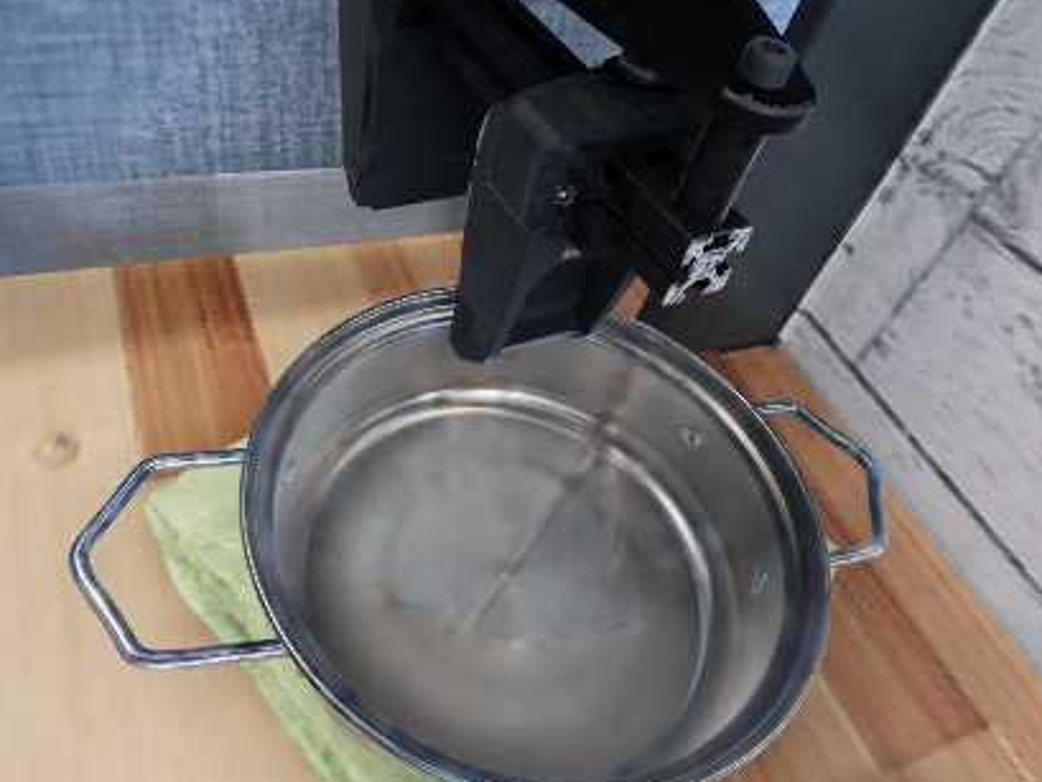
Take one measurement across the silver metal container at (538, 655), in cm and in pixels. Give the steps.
Physical span ≈ 9.9 cm
Edges: (249, 433), (815, 679)
Span in pixels = sqrt((815 - 249)^2 + (679 - 433)^2) = 617 px
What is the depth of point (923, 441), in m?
0.201
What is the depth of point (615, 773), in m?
0.143
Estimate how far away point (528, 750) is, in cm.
14.3
